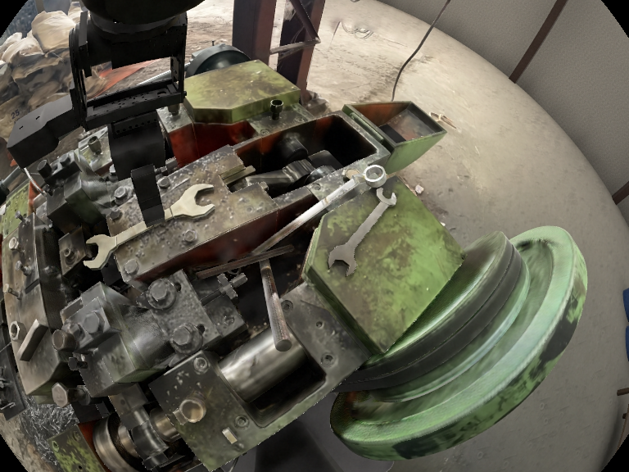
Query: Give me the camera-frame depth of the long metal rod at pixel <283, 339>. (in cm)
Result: 22.7
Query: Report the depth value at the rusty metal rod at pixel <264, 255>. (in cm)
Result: 40.3
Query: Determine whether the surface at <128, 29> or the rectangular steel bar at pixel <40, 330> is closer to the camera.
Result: surface at <128, 29>
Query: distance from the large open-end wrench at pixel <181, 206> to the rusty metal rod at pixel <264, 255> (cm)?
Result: 15.1
